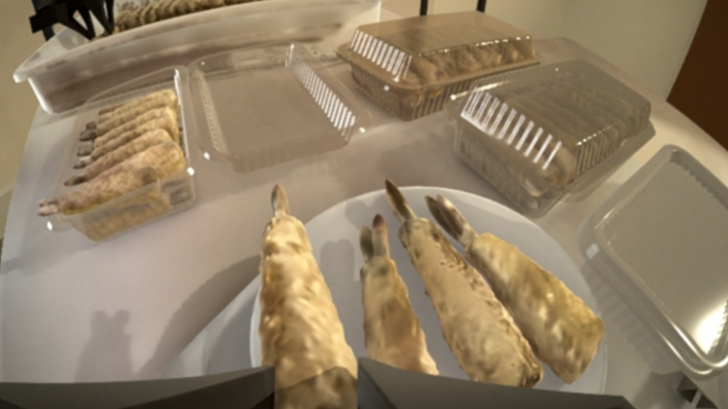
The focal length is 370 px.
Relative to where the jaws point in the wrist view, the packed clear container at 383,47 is 164 millimetres up.
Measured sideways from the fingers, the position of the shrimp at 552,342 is 82 millimetres right.
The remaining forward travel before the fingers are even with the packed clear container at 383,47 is 187 millimetres.
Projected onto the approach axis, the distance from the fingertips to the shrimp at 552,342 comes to 26 millimetres.
